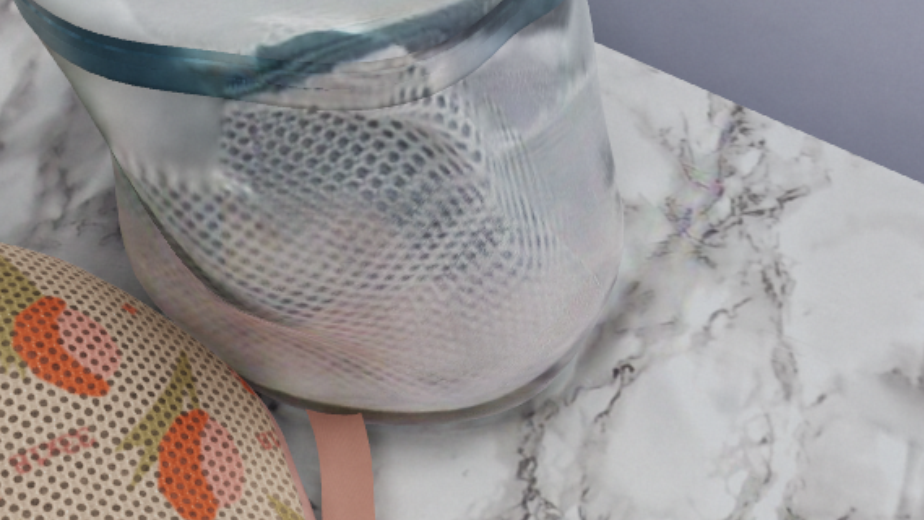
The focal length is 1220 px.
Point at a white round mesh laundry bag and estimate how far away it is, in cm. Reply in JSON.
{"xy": [413, 130], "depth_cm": 29.5}
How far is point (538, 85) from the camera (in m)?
0.332
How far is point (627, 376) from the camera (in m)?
0.442
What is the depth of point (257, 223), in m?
0.299
